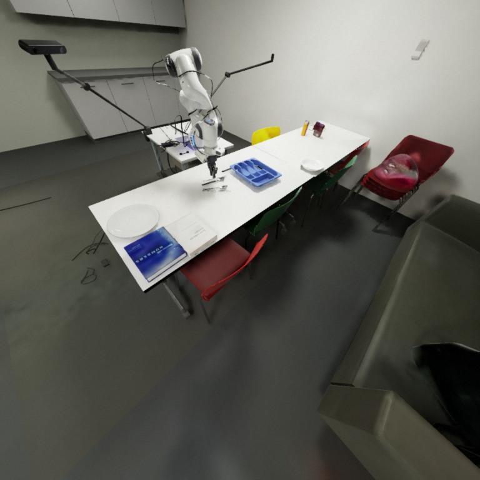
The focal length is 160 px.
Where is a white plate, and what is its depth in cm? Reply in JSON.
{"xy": [140, 217], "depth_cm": 98.7}
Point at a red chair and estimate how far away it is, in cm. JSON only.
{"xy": [214, 267], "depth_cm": 115.0}
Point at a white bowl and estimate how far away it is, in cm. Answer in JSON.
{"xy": [306, 162], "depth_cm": 154.8}
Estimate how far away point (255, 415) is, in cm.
102.7
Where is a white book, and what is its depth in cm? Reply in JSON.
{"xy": [184, 230], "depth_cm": 90.3}
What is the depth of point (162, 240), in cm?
85.6
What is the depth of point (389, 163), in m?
1.744
